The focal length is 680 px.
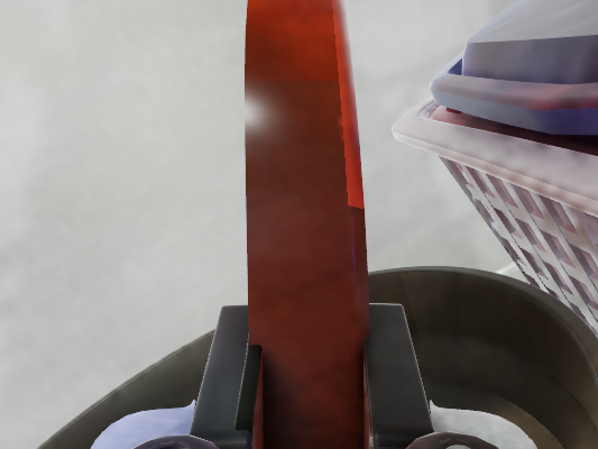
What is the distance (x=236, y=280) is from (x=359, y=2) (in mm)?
206

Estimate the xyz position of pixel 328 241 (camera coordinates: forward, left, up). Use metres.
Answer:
(0.095, -0.004, -0.002)

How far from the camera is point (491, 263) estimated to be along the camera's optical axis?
1.687 ft

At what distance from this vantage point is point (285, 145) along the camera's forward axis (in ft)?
0.324

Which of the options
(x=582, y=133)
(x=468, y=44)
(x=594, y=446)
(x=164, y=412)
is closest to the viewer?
(x=164, y=412)

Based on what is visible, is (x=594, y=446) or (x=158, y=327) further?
(x=158, y=327)

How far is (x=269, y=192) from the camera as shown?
0.096 metres

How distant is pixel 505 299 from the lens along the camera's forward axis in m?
0.234

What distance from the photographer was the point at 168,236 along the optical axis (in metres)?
0.449

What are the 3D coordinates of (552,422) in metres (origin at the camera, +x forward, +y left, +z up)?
(0.219, -0.082, -0.064)

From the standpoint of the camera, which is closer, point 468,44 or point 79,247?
point 468,44

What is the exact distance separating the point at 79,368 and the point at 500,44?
1.140ft

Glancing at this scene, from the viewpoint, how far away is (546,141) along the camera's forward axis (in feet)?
0.552

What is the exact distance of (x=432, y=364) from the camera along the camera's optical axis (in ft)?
0.921

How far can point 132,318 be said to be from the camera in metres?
0.450

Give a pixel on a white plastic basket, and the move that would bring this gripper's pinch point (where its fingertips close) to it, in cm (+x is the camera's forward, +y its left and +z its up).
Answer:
(576, 188), offset (1.4, -4.9, 2.9)

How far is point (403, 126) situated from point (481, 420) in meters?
0.184

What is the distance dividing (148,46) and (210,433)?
15.28 inches
